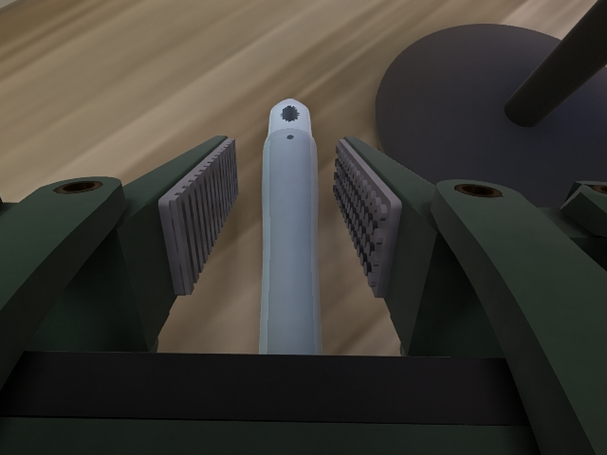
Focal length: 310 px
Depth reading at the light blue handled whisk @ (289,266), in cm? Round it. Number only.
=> 11
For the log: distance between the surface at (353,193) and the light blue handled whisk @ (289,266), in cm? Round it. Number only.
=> 4
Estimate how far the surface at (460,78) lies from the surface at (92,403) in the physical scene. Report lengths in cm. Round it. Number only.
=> 20
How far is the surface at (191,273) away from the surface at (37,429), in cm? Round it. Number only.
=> 5
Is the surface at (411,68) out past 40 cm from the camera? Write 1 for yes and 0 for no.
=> 0
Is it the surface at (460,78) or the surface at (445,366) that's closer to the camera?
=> surface at (445,366)
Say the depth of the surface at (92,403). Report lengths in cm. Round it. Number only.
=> 2
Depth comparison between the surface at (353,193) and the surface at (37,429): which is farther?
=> surface at (353,193)
